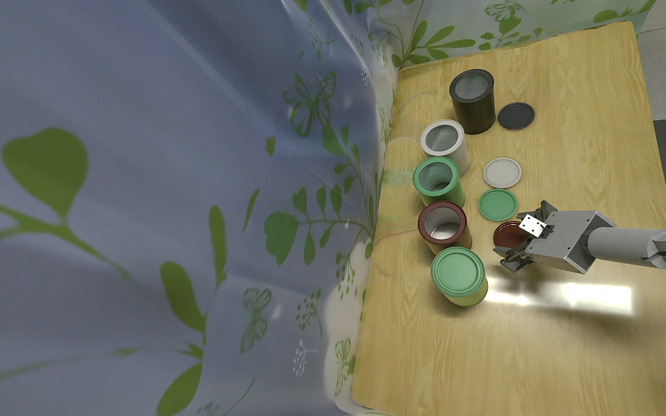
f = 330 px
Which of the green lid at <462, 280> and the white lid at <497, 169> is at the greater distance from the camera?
the white lid

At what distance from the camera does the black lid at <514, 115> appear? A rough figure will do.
87 cm

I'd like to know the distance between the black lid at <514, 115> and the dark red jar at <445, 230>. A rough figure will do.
36 cm

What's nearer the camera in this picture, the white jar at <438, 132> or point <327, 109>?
point <327, 109>

